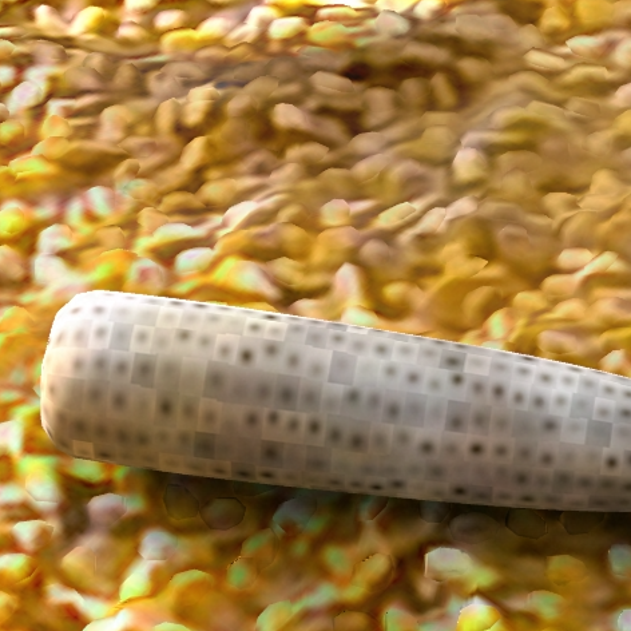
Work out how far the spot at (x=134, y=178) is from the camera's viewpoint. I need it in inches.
The camera sees the spot at (x=134, y=178) at a depth of 37.5 in.
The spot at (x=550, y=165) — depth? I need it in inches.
The distance from the camera to the spot at (x=550, y=165) is 37.3 in.
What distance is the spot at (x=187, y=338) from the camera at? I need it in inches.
Relative to the camera, the spot at (x=187, y=338) sits at a depth of 33.4 in.
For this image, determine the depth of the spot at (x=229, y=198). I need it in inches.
In this image, the depth of the spot at (x=229, y=198) is roughly 37.3 in.
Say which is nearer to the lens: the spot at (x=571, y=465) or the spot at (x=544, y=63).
Comparing the spot at (x=571, y=465) and the spot at (x=544, y=63), the smaller distance from the camera belongs to the spot at (x=571, y=465).
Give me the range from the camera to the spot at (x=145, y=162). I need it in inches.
From the lens, the spot at (x=145, y=162) is about 37.8 in away.
